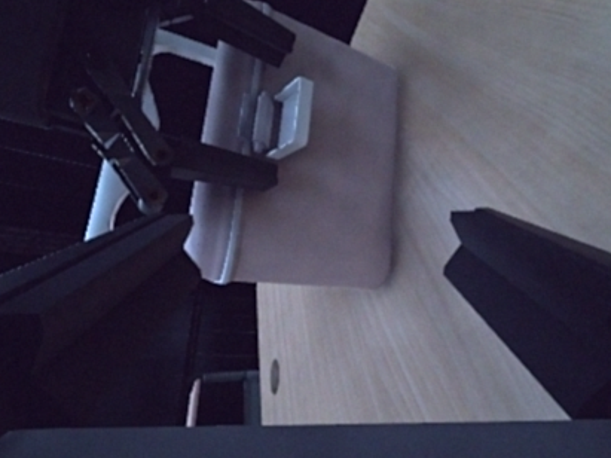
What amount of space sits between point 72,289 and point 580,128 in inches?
7.30

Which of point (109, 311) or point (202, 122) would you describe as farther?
point (202, 122)

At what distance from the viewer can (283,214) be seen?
20.9cm

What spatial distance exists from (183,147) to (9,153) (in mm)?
1794

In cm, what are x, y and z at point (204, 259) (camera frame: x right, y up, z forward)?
(-6.2, -1.9, 19.1)

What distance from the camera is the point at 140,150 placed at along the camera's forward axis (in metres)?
0.168

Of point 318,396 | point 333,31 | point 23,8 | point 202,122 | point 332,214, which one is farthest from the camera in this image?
point 202,122

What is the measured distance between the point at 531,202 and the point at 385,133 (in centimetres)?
13.6

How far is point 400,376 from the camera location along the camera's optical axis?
0.211m

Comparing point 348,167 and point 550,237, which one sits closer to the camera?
point 550,237

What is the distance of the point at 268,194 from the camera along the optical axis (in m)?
0.207

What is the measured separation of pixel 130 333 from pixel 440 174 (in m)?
0.200

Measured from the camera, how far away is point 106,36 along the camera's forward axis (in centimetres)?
14.4

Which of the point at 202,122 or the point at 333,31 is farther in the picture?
the point at 202,122

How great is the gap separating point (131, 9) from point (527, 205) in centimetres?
21.4

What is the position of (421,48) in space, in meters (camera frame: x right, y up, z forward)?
(0.097, 0.150, 0.248)

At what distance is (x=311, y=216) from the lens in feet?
0.710

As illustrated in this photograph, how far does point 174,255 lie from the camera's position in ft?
0.300

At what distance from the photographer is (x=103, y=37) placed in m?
0.143

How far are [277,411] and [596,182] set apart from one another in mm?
457

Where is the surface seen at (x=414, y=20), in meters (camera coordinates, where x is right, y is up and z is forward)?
(0.097, 0.185, 0.265)

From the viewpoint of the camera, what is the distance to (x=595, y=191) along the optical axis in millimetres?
119

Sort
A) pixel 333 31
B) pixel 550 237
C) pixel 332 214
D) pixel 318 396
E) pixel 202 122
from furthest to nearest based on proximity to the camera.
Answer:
pixel 202 122 > pixel 333 31 > pixel 318 396 > pixel 332 214 > pixel 550 237
